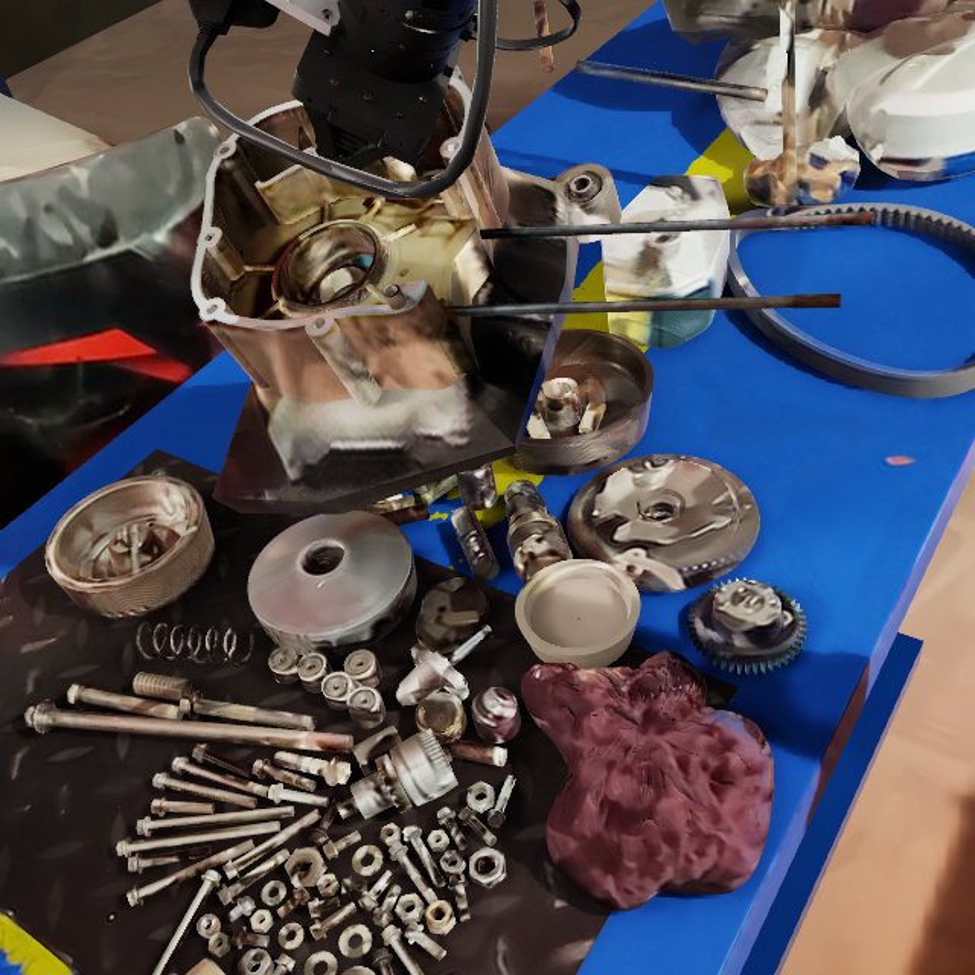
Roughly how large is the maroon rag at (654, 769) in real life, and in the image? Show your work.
Real span ≈ 11.3 cm
Opposite edges: (637, 668), (675, 891)
Span in the image = sqrt((675 - 637)^2 + (891 - 668)^2) = 226 px
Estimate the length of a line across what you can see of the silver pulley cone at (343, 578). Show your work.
Real span ≈ 10.9 cm
Opposite edges: (259, 621), (411, 545)
Span in the image = sqrt((411 - 259)^2 + (621 - 545)^2) = 170 px
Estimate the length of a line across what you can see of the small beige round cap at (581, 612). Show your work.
Real span ≈ 7.5 cm
Opposite edges: (516, 601), (636, 622)
Span in the image = sqrt((636 - 516)^2 + (622 - 601)^2) = 122 px
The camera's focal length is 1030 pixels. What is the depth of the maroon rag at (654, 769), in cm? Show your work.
Depth = focal length * real span / span in the image = 1030 * 11.3 / 226 = 51.5 cm
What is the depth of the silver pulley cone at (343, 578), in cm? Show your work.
Depth = focal length * real span / span in the image = 1030 * 10.9 / 170 = 66.0 cm
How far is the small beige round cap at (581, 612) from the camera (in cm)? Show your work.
Depth = focal length * real span / span in the image = 1030 * 7.5 / 122 = 63.3 cm
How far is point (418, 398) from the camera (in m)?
0.541
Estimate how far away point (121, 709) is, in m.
0.643
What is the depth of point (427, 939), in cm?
51.0
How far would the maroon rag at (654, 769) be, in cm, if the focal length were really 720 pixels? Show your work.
Depth = focal length * real span / span in the image = 720 * 11.3 / 226 = 36.0 cm
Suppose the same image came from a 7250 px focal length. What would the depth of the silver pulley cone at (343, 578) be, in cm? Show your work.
Depth = focal length * real span / span in the image = 7250 * 10.9 / 170 = 464.9 cm
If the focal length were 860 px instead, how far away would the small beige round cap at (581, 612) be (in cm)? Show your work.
Depth = focal length * real span / span in the image = 860 * 7.5 / 122 = 52.9 cm
